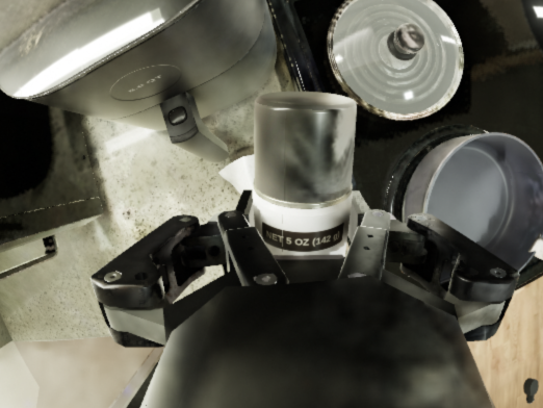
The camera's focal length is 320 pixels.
Q1. The black air fryer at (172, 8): nearer than 20 cm to the end effector's fingertips? True or false?
A1. True.

